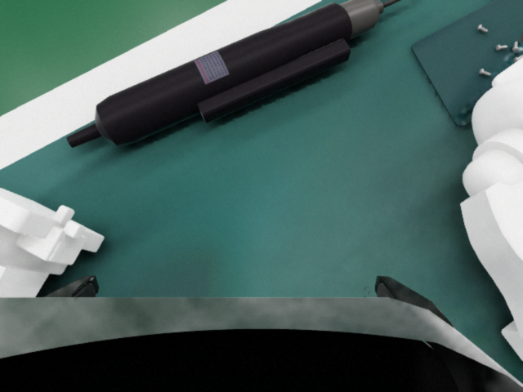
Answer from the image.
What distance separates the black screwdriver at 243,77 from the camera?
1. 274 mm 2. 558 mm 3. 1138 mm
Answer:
1
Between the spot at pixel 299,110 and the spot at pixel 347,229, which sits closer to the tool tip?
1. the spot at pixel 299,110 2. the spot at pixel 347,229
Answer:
2
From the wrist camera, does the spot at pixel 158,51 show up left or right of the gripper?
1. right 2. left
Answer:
2
